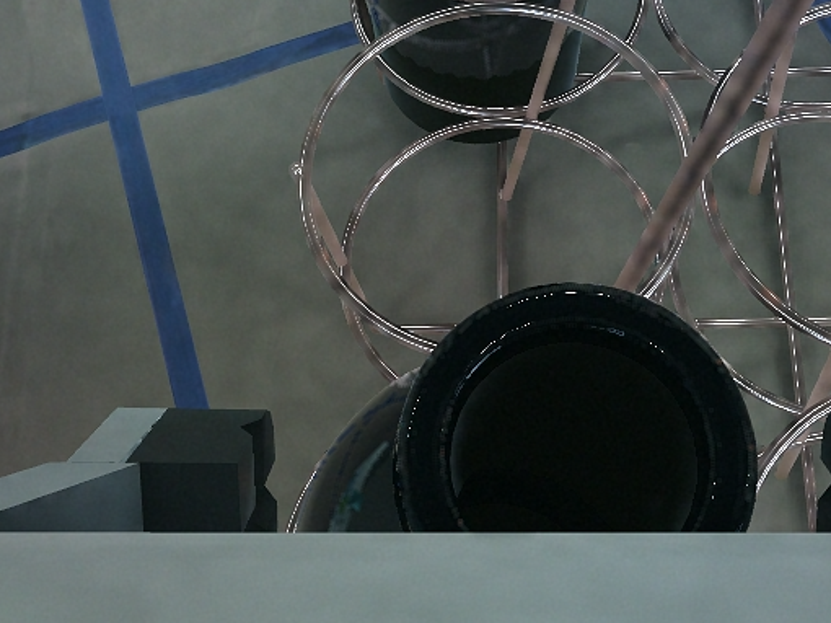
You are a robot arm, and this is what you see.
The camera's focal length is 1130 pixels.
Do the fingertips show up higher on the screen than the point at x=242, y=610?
yes
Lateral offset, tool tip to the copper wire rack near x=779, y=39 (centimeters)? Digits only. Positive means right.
2.3
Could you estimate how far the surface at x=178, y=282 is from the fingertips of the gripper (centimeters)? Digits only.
26.9
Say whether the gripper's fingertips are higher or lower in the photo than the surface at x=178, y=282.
lower
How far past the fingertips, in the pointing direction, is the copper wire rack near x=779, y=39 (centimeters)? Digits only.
0.6
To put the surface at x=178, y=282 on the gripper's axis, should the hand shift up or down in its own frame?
down
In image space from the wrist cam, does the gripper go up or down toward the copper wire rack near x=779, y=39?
up
